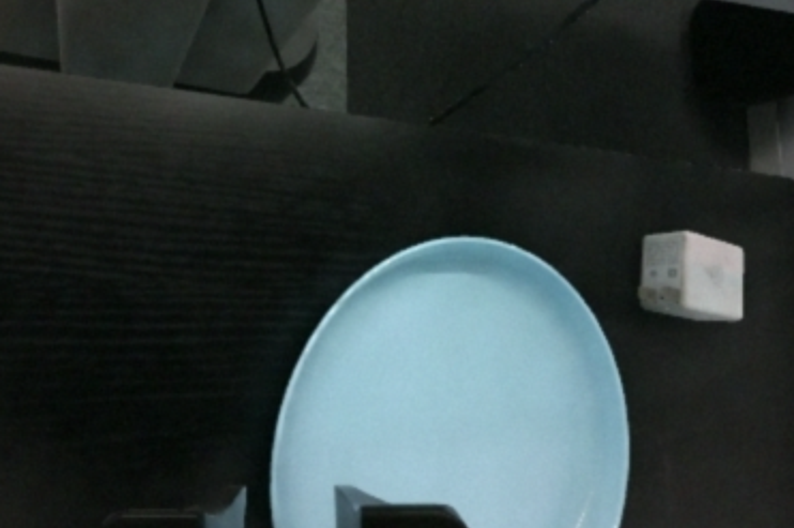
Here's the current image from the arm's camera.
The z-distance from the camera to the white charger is two hundred ninety-two millimetres.
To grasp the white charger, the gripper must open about fifty-five millimetres.
